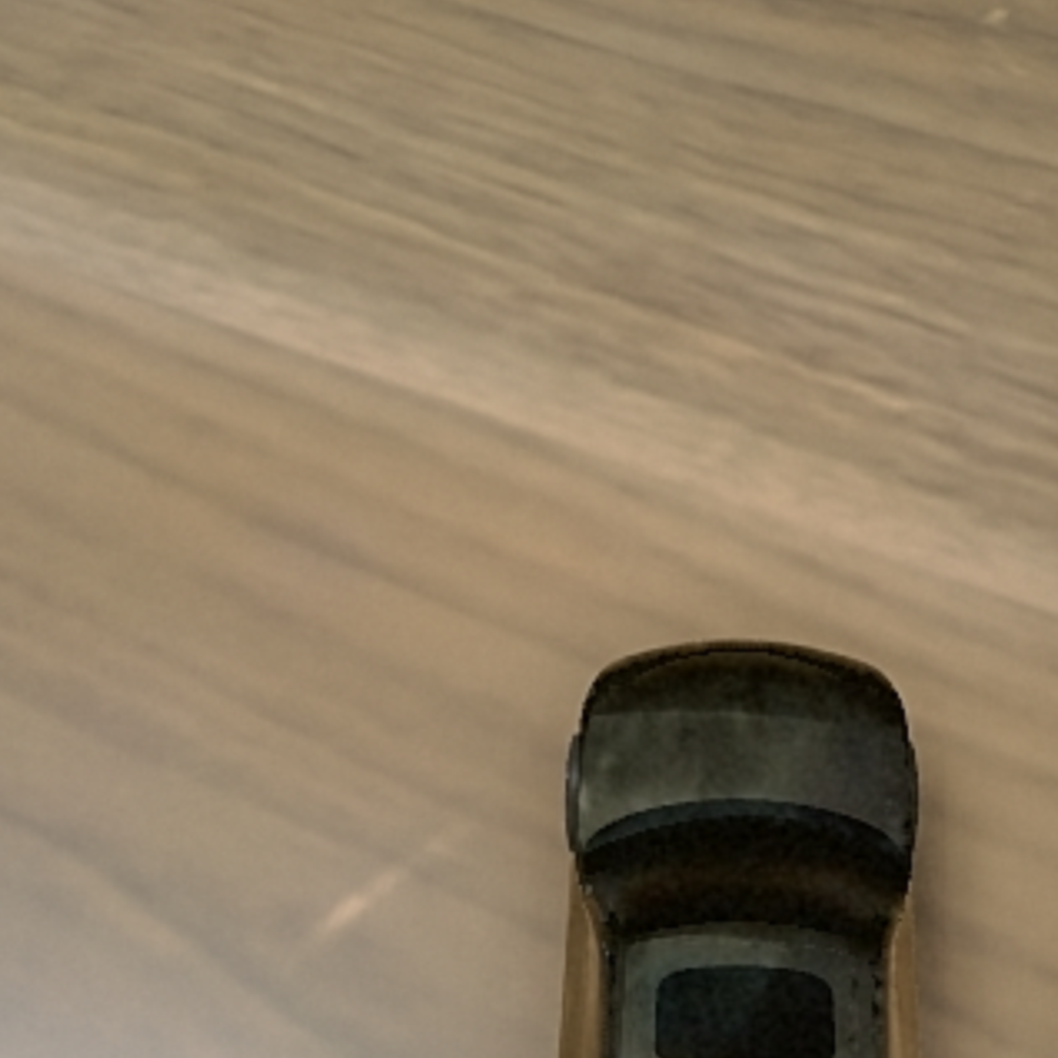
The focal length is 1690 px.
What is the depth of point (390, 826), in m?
0.151
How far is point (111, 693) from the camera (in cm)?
15.8
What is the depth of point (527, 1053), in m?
0.140
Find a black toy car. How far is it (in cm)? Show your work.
Pixel: (700, 823)
Opposite edges: (558, 1044), (917, 1044)
Apparent size = 917 − 558 = 359 px
Actual size ≈ 2.7 cm
Distance = focal length × actual size ÷ apparent size = 1690 × 2.7 ÷ 359 = 12.7 cm
